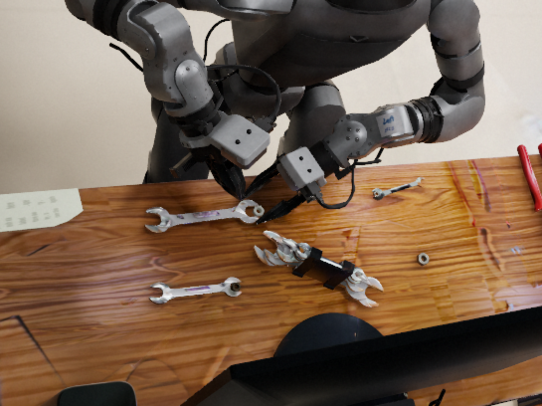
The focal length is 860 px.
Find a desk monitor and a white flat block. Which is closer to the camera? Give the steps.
Desk monitor: at (357, 380), depth ≈ 86.5 cm
White flat block: at (55, 213), depth ≈ 112.6 cm
Comparison: 86.5 < 112.6
Answer: desk monitor
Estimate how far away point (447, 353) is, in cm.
90.0
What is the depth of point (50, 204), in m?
1.13
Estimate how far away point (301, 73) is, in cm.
117.5
